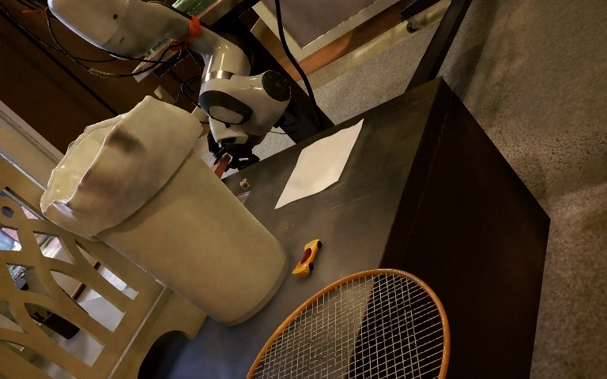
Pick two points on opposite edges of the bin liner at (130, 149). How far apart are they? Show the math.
Real size ~ 22.5 cm
Edges: (58, 225), (173, 105)
Apparent size = sqrt((173 - 58)**2 + (225 - 105)**2) = 166 px
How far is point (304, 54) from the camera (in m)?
3.292
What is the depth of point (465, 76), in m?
1.876
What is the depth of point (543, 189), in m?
1.276
